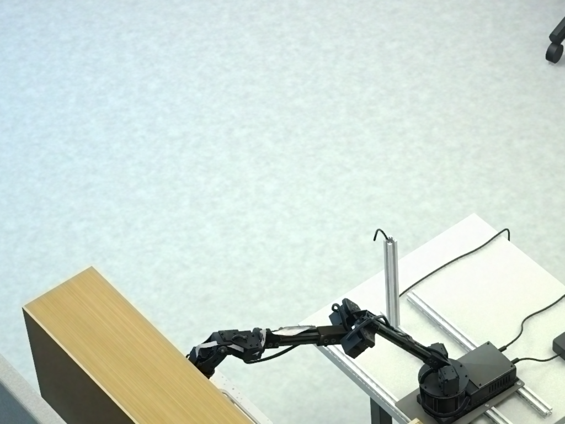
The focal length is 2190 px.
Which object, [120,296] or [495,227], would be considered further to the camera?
[495,227]

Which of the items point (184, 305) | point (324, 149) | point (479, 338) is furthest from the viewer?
point (324, 149)

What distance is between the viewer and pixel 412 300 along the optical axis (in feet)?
14.928

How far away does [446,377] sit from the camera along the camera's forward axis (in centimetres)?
421.3

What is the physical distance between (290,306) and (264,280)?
114 millimetres

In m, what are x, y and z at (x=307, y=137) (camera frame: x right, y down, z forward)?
(0.066, -0.200, 5.919)

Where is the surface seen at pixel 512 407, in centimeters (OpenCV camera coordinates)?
(45.6, 38.8, 435.5)

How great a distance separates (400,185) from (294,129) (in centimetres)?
36.4

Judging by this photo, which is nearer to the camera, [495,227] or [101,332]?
[101,332]

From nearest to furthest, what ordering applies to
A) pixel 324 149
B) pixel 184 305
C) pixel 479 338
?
pixel 479 338
pixel 184 305
pixel 324 149

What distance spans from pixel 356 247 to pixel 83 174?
0.788 meters

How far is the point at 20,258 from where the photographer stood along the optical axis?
566.7cm

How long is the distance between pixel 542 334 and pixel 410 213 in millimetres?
1250

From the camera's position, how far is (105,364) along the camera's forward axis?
13.114 feet

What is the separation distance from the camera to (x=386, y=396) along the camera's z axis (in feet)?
14.334

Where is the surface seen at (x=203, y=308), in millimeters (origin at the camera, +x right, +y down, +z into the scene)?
(-197, 243, 5505)

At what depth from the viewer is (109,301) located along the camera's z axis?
410.7cm

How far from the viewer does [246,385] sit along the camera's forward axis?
5.320 m

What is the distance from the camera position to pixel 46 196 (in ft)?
19.104

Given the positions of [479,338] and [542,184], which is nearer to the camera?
[479,338]

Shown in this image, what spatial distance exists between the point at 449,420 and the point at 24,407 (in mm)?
857

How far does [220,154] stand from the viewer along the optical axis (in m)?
5.893

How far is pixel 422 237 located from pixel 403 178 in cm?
22.3
